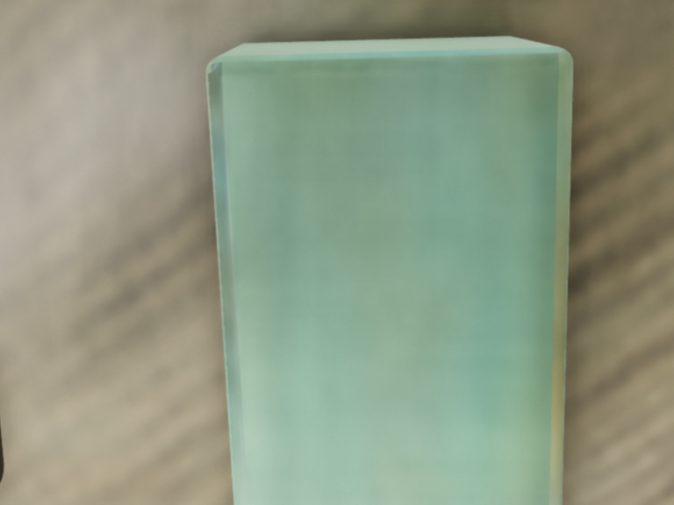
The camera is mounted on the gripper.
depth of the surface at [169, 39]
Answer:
4.2 in, roughly.
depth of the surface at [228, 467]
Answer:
4.7 in, roughly.
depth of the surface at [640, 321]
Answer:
4.5 in, roughly.
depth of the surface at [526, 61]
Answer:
3.1 in, roughly.
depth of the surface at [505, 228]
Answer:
3.2 in, roughly.
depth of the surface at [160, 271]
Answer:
4.4 in, roughly.
